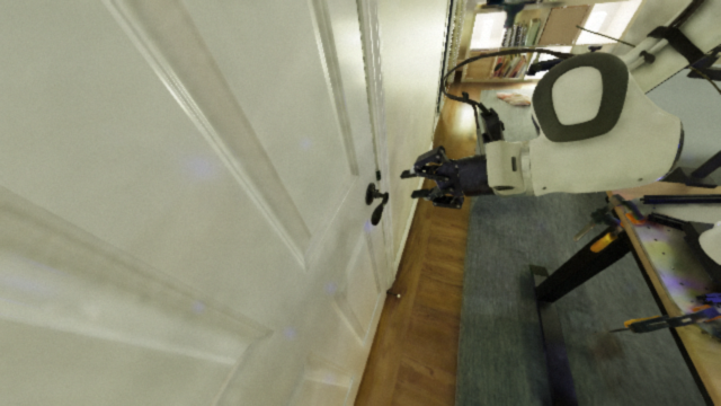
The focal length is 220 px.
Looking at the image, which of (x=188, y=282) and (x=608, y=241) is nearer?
(x=188, y=282)

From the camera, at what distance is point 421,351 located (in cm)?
111.6

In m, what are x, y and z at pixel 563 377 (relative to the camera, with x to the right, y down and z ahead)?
(0.852, 0.729, 0.924)

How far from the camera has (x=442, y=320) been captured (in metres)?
1.191

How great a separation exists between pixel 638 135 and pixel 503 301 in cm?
122.9

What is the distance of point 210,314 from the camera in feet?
0.754

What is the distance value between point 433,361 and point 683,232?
3.253 feet

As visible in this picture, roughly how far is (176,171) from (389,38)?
22.27 inches

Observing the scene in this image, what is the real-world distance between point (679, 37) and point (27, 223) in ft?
2.124

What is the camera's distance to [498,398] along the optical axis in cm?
96.2

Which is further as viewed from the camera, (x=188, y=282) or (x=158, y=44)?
(x=188, y=282)

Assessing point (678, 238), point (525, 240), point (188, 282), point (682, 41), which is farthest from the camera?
point (525, 240)

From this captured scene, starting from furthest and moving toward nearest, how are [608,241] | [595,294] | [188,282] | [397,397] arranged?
1. [595,294]
2. [397,397]
3. [608,241]
4. [188,282]

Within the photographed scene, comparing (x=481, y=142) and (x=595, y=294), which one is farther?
(x=595, y=294)

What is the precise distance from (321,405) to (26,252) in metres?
0.702

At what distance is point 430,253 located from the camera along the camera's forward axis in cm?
145.5

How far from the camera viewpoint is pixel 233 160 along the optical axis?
0.732 ft

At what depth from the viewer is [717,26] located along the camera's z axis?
266 millimetres

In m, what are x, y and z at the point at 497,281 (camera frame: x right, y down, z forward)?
(0.793, 0.453, 1.277)

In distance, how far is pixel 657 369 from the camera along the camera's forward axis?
952 mm

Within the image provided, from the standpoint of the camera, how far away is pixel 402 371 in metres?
1.074

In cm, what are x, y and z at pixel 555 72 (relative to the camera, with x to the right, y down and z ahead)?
(25.6, -17.0, 28.8)

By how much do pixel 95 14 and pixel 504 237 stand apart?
1.749m
